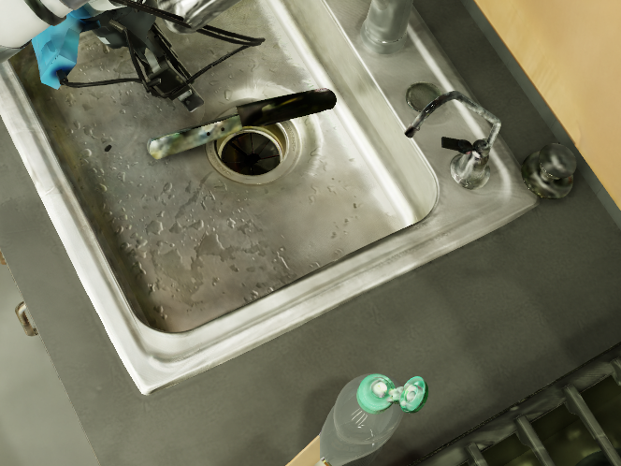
Let me know the depth of the point at 307,231. [cm] Answer: 128 centimeters
The point at 187,259 from the knife @ 266,108, distance (cm)? Answer: 22 centimeters
Is the knife @ 266,108 at a shallower depth than the point at 230,35? True or false? Answer: false
How far is the sink stopper @ 539,171 from me, looking through this camera (cm)? Answer: 120 centimeters
dist the point at 307,231 to the point at 171,113 (cm)? Answer: 23 centimeters
How far is the sink stopper @ 539,171 from the point at 481,270 (cm)? Answer: 14 centimeters
The point at 171,113 — depth (cm)? Answer: 133 centimeters
Give me the depth of the point at 187,259. [cm] Answer: 125 centimeters
